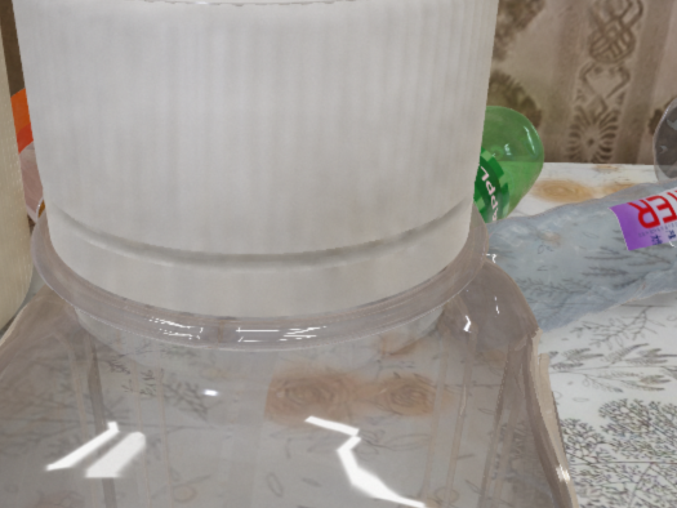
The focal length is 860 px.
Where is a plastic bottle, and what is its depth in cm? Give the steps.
Position in the image: (589, 272)
Endpoints: (608, 194), (636, 300)
Apparent span = sqrt((636 - 608)^2 + (300 - 194)^2) = 110 px
Real span: about 5.2 cm
Distance = focal length * real span / apparent span = 860 * 5.2 / 110 = 40.7 cm
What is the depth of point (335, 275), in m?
0.057
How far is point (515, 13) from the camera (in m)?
0.551
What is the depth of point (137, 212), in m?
0.056
